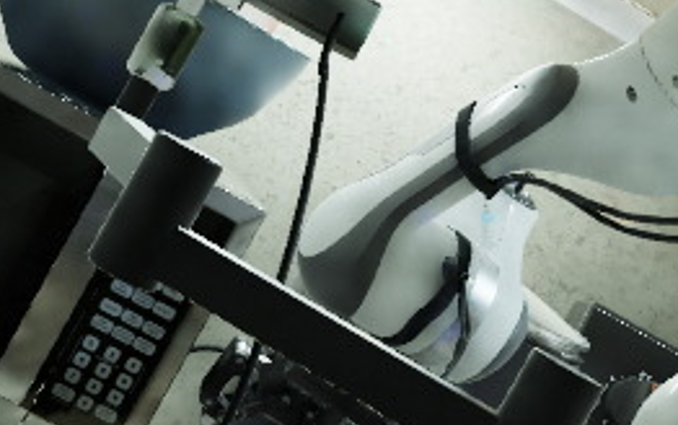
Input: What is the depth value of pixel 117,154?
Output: About 0.99 m
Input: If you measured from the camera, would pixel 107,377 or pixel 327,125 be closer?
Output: Pixel 107,377
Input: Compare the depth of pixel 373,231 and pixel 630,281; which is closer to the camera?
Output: Pixel 373,231
